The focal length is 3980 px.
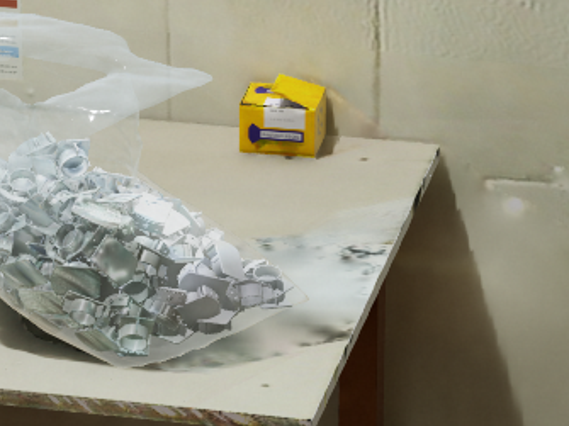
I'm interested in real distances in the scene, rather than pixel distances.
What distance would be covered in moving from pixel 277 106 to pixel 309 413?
556mm

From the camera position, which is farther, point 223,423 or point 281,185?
point 281,185

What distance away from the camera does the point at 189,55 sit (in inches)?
153.19

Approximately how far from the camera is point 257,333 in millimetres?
3481

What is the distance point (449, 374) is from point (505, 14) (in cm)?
39.1

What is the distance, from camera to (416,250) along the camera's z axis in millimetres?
3922

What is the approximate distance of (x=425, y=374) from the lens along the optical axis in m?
3.975

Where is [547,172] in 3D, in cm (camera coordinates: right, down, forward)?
(25.5, -4.0, 385.9)

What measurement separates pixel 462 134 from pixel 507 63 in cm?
8.8

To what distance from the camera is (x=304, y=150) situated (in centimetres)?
383.6

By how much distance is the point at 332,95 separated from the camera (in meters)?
3.876

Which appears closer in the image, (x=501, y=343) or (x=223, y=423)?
(x=223, y=423)

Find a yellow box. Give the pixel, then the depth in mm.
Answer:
[267, 117], 3829 mm

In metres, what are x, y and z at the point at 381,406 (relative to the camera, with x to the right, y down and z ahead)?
(0.096, 0.193, 3.957)

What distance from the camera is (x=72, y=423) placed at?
13.398ft

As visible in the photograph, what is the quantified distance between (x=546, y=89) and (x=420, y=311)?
0.275 meters

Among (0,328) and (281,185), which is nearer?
(0,328)

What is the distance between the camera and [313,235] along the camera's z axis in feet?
12.055
